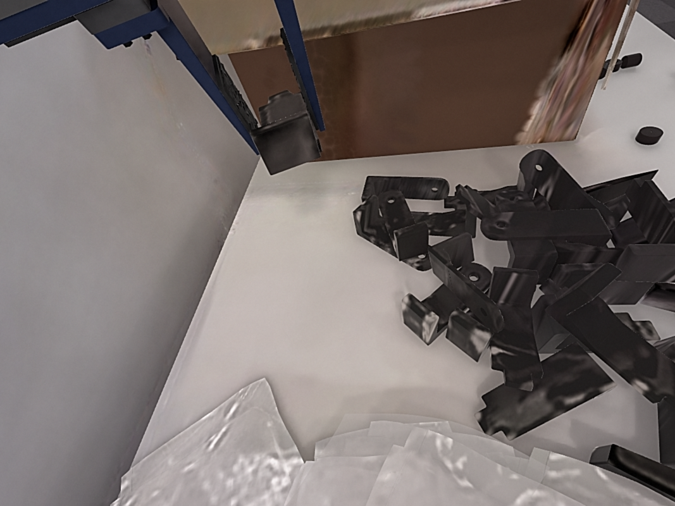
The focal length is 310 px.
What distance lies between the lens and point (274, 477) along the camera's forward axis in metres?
0.207

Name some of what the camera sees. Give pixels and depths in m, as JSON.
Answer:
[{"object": "heaped bracket", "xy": [524, 410], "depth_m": 0.193}]

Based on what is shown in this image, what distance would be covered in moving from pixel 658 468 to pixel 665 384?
4.4 centimetres

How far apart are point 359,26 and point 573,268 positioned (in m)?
0.238

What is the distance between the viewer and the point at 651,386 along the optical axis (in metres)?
0.170

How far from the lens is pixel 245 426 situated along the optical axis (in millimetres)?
232

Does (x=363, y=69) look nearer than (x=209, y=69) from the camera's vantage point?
No

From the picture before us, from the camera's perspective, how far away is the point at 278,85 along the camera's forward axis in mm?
359

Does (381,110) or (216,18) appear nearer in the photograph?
(216,18)

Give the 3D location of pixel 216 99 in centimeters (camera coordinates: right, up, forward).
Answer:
(-6.0, 7.6, 15.8)

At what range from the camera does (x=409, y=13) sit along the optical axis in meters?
0.219

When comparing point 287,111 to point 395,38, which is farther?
point 395,38

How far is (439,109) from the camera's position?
0.348 metres

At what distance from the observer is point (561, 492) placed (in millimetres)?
168

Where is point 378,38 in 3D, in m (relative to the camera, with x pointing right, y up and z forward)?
(0.041, 0.209, 0.303)

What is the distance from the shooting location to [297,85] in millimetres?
355

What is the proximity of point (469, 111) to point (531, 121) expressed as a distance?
0.069m

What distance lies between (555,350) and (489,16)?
286 millimetres
